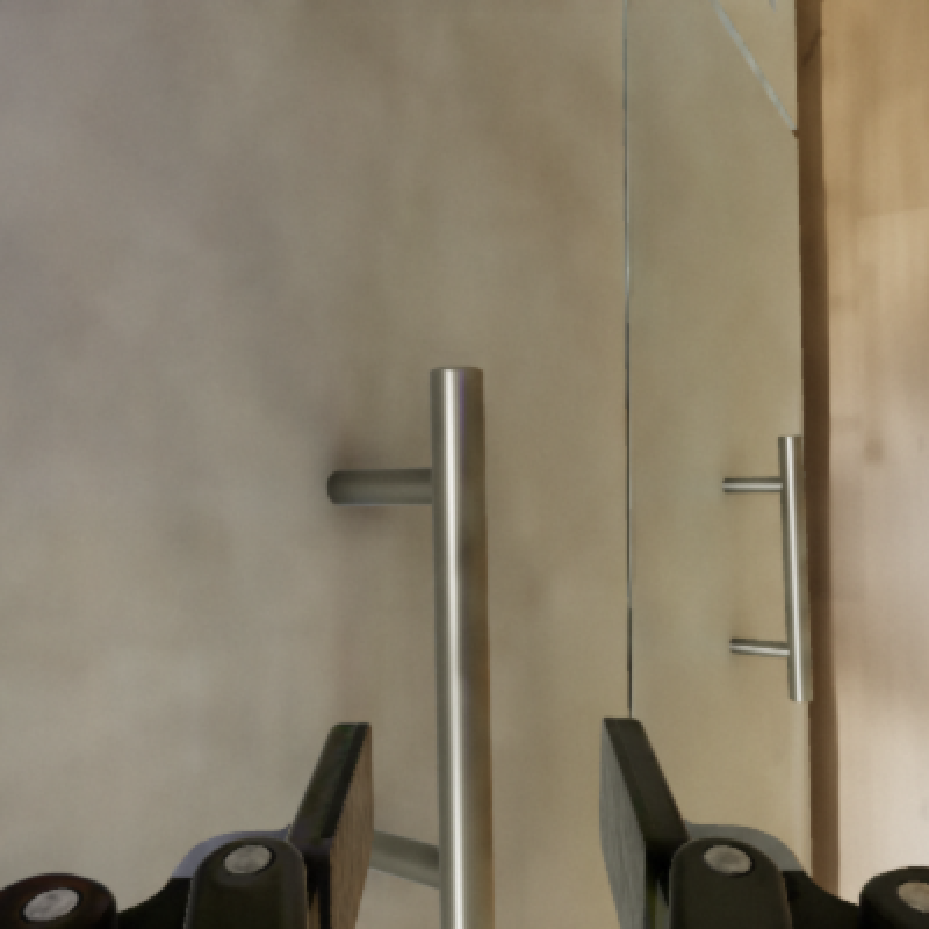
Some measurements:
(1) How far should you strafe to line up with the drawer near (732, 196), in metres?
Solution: 0.135 m to the right
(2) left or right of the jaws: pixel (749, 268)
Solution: right
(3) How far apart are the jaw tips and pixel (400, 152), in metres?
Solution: 0.152 m
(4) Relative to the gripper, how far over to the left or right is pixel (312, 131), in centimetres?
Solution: 3.8 cm to the left
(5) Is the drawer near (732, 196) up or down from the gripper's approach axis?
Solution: up
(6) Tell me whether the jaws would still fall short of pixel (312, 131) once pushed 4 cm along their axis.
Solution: yes
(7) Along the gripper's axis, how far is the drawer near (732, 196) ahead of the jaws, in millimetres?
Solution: 346 mm
